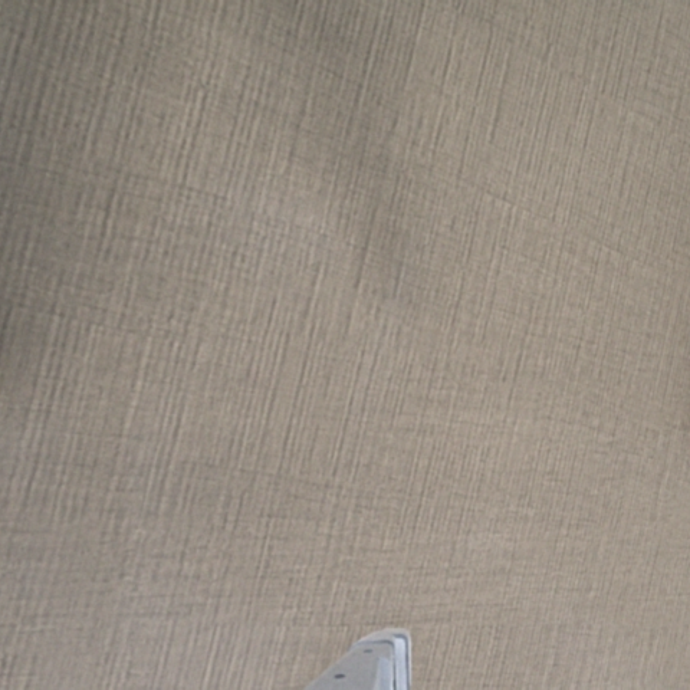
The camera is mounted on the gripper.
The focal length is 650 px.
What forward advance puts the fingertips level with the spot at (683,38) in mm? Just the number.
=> 84
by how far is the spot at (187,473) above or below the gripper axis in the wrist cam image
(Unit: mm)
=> 29 up
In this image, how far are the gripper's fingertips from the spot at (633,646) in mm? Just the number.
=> 116
